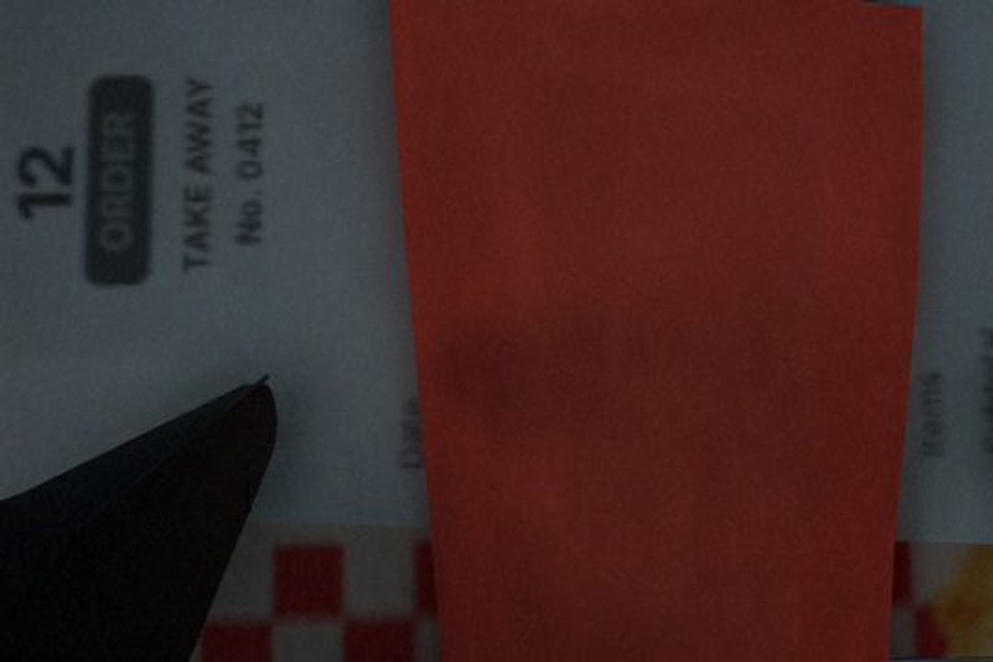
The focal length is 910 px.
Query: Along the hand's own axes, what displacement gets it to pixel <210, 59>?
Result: 0.050 m left, 0.028 m up and 0.028 m forward
